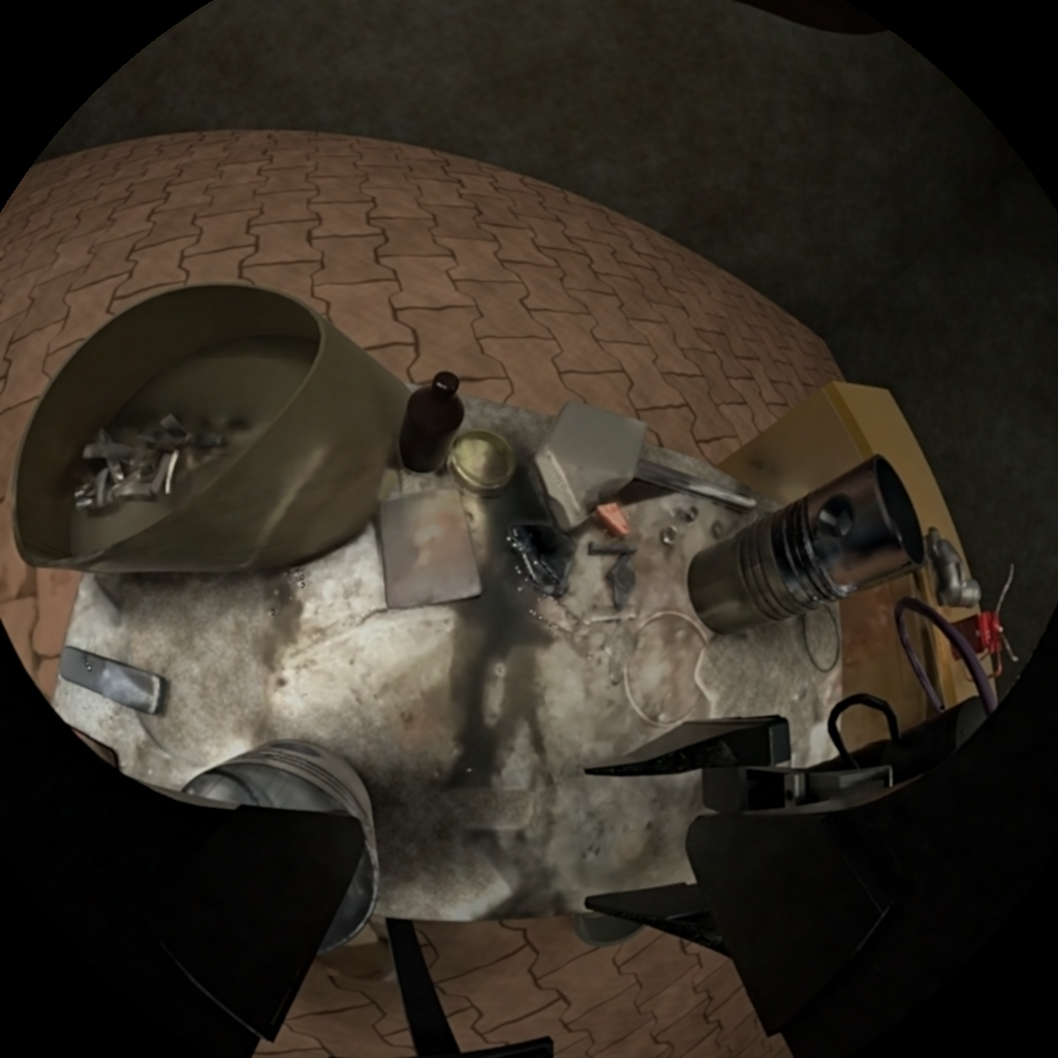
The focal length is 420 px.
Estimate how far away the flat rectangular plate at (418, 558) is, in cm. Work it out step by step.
Physical span ~ 9.6 cm
Edge pixels: (417, 492), (434, 603)
Span in pixels = sqrt((434 - 417)**2 + (603 - 492)**2) = 112 px
Distance from the camera = focal length * physical span / span in pixels = 420 * 9.6 / 112 = 36.0 cm
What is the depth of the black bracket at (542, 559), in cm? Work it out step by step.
Physical span ~ 5.2 cm
Edge pixels: (516, 552), (571, 567)
Span in pixels = sqrt((571 - 516)**2 + (567 - 552)**2) = 57 px
Distance from the camera = focal length * physical span / span in pixels = 420 * 5.2 / 57 = 38.3 cm
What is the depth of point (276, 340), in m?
0.327
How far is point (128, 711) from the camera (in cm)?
20.1
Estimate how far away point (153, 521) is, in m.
0.232
